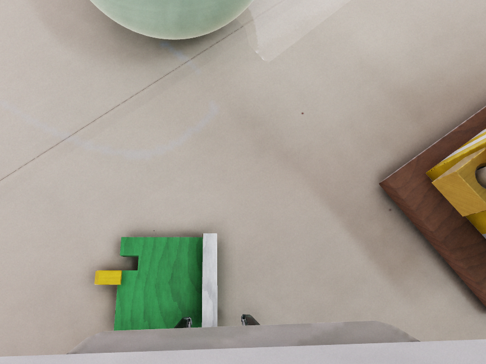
1. The spot at pixel (76, 106): left or right of the hand?
I'd say left.
2. The spot at pixel (64, 104): left or right of the hand?
I'd say left.
3. The spot at pixel (163, 289): left or right of the hand?
I'd say left.
4. How far should the fingers shift up or down, in the wrist frame, to be in line with the spot at pixel (76, 106)? A rough figure will do.
A correction of 8 centimeters up.
